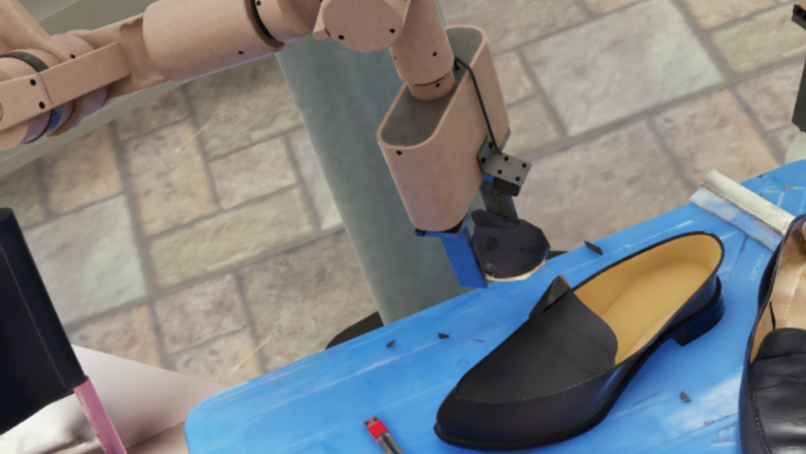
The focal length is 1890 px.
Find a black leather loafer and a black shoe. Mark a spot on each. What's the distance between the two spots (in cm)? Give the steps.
Black leather loafer: pixel (794, 444), depth ≈ 146.6 cm
Black shoe: pixel (596, 339), depth ≈ 157.8 cm
Difference across the image ≈ 16.4 cm
Depth difference = 157.8 - 146.6 = 11.2 cm
Total distance = √(difference across the image² + depth difference²) = √(16.4² + 11.2²) = 19.9 cm
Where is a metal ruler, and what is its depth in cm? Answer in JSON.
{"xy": [755, 217], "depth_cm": 172.2}
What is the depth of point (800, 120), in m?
1.547
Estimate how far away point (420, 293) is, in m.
2.075
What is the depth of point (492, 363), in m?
1.598
